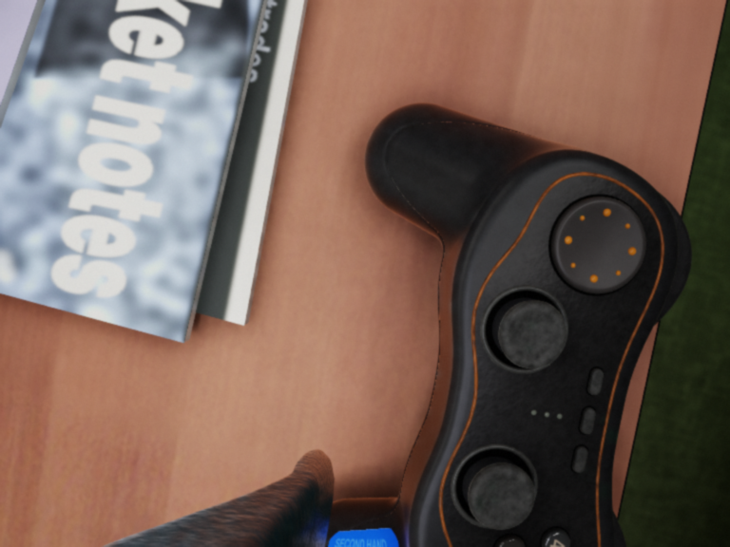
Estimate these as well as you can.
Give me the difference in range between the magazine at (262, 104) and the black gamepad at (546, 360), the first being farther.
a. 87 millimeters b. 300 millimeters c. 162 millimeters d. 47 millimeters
d.
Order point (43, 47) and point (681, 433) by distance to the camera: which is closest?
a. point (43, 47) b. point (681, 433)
a.
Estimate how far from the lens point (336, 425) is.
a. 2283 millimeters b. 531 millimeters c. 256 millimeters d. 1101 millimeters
c.
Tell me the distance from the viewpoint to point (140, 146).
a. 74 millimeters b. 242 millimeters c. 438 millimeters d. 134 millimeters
b.
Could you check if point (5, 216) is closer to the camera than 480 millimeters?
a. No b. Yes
b.
